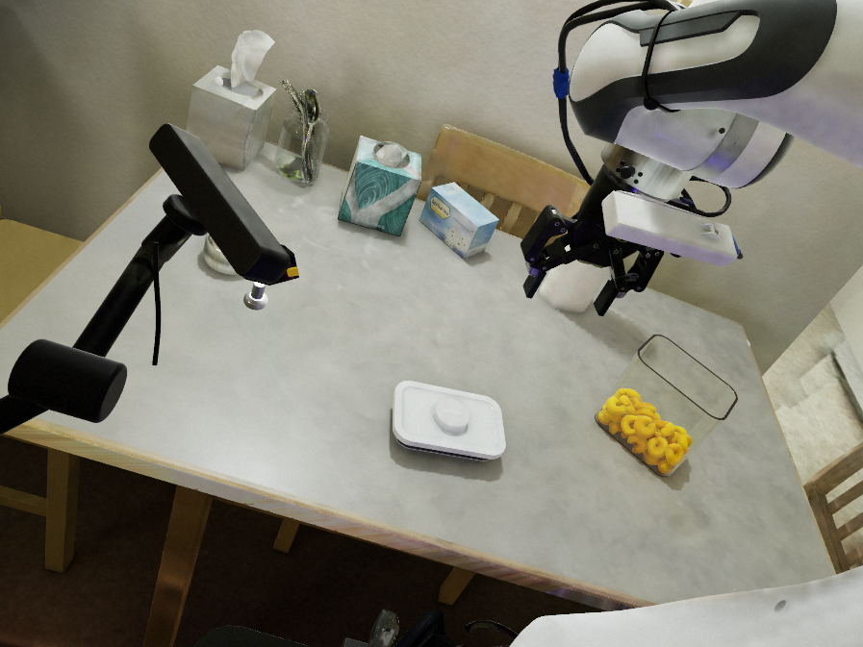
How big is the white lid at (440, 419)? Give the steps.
True size ≈ 16.1 cm
Edges: (392, 411), (504, 431)
Apparent size = √((504 − 392)² + (431 − 411)²) = 114 px
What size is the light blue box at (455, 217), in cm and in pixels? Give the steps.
True size ≈ 14.9 cm
Edges: (428, 195), (487, 244)
Apparent size = √((487 − 428)² + (244 − 195)²) = 77 px
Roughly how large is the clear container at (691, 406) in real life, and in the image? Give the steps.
True size ≈ 17.7 cm
Edges: (627, 449), (700, 362)
Apparent size = √((700 − 627)² + (449 − 362)²) = 114 px
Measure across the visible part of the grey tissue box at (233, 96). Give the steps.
True size ≈ 14.6 cm
Edges: (192, 87), (273, 105)
Apparent size = √((273 − 192)² + (105 − 87)²) = 83 px
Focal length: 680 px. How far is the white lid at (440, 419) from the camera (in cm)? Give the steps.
Depth = focal length × true size / apparent size = 680 × 16.1 / 114 = 96.0 cm
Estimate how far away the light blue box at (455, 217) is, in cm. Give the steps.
Depth = focal length × true size / apparent size = 680 × 14.9 / 77 = 131.6 cm
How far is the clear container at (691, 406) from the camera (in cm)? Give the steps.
Depth = focal length × true size / apparent size = 680 × 17.7 / 114 = 105.6 cm
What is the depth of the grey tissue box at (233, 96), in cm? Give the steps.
Depth = focal length × true size / apparent size = 680 × 14.6 / 83 = 119.6 cm
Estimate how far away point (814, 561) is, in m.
1.039
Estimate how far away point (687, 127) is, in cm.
50.7
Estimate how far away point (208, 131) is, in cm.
119.3
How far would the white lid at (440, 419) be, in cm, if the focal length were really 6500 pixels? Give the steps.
Depth = focal length × true size / apparent size = 6500 × 16.1 / 114 = 918.0 cm
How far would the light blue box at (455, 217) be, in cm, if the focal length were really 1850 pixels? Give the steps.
Depth = focal length × true size / apparent size = 1850 × 14.9 / 77 = 358.0 cm
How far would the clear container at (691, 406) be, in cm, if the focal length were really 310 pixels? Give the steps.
Depth = focal length × true size / apparent size = 310 × 17.7 / 114 = 48.1 cm
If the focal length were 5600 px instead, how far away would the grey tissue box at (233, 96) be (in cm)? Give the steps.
Depth = focal length × true size / apparent size = 5600 × 14.6 / 83 = 985.1 cm
